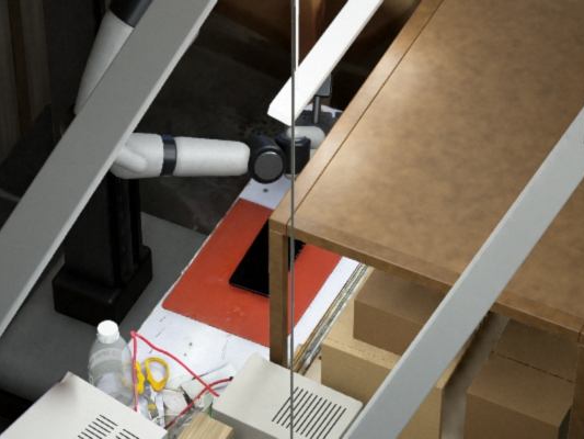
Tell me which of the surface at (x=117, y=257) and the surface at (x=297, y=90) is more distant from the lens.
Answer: the surface at (x=117, y=257)
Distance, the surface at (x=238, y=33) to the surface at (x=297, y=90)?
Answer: roughly 203 centimetres
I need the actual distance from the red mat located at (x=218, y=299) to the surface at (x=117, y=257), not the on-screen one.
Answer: roughly 58 centimetres
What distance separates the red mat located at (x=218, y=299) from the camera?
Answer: roughly 419 centimetres
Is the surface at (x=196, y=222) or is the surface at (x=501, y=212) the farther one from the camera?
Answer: the surface at (x=196, y=222)
